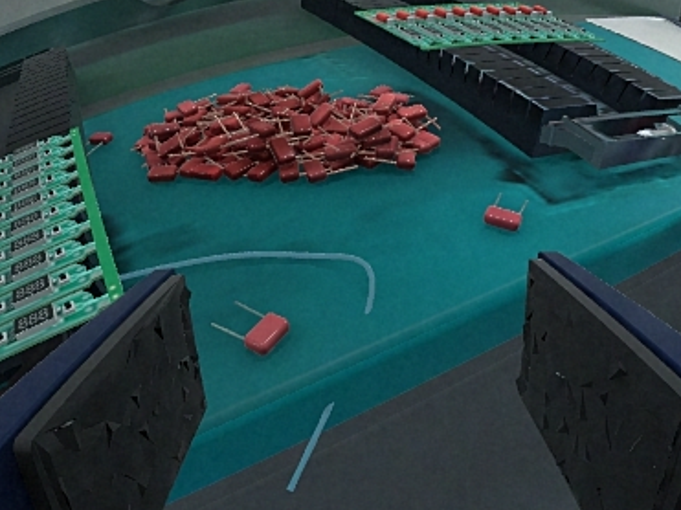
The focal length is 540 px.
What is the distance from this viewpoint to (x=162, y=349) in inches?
2.88

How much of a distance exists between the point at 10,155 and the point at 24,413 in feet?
0.932

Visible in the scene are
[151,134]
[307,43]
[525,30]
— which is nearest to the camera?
[151,134]

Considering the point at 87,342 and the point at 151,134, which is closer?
the point at 87,342

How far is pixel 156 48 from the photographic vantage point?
51.4cm

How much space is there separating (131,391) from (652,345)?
5.9 cm

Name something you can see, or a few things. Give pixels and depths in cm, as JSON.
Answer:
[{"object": "black slotted rack", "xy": [628, 129], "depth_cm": 29.4}, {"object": "green circuit board panel", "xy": [522, 24], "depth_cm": 38.9}]

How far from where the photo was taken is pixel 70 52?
1.851 feet

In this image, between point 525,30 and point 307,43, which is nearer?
point 525,30

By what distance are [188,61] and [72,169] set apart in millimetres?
256

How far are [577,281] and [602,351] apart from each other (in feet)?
0.052

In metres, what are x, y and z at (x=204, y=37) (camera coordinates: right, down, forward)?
(-0.139, -0.228, 0.525)

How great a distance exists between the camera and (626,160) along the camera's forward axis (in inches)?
10.41

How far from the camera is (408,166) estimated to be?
27.3 centimetres

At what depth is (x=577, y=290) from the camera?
0.224ft

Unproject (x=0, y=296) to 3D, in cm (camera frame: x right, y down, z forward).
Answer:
(-12.4, 1.0, 17.3)

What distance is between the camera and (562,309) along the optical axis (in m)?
0.069

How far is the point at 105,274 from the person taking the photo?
0.576 ft
